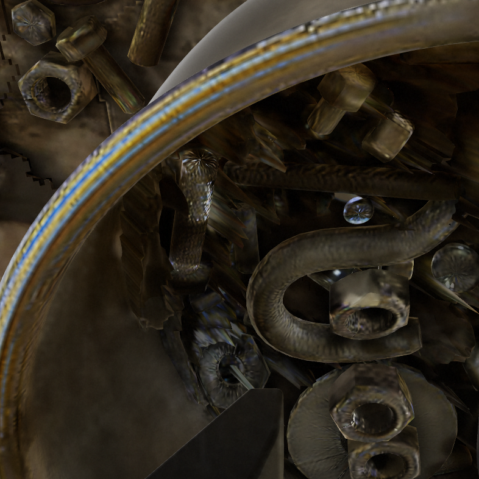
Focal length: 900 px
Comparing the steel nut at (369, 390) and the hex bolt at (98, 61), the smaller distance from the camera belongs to the steel nut.
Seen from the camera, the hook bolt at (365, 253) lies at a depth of 0.15 m.
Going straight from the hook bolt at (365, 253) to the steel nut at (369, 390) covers 0.03 m.
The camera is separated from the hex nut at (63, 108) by 0.20 m.
